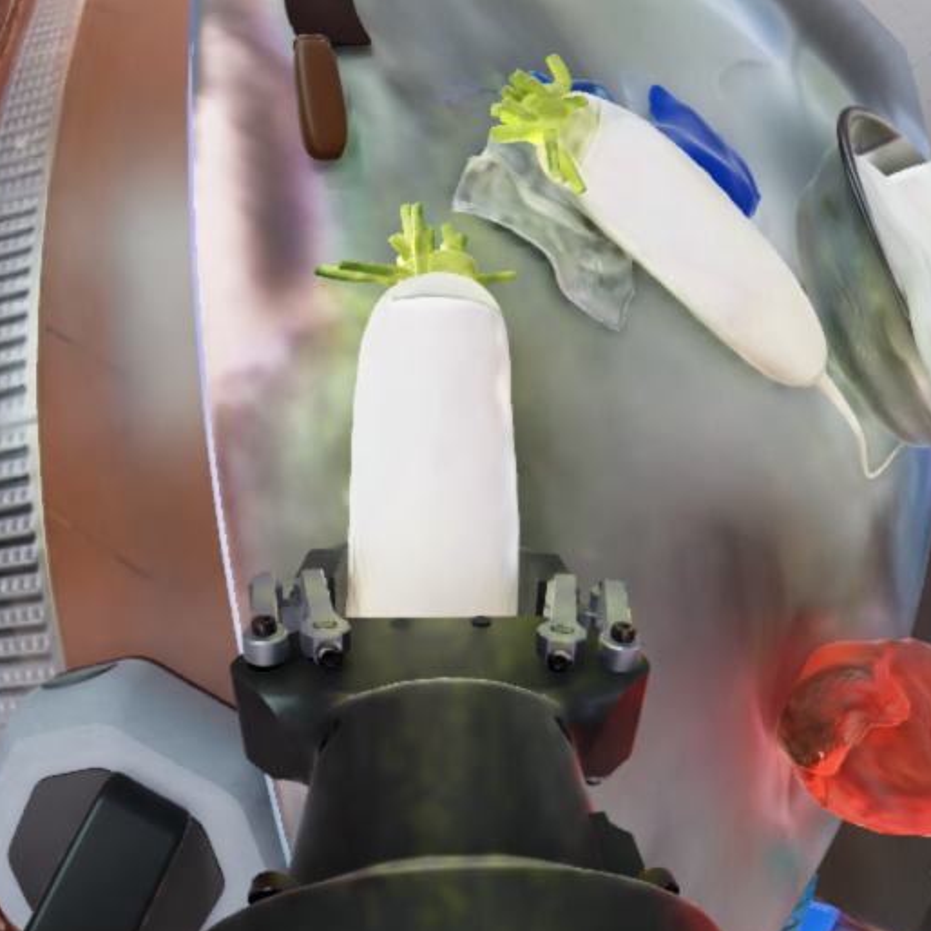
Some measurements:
Q: Compute the displacement from the fingertips to the kitchen knife located at (317, 28) in the end-effector frame. A rough figure will do. Reply in plain English.
A: To land the fingertips on the kitchen knife located at (317, 28), translate the gripper 7 cm to the left, 31 cm up and 14 cm forward.
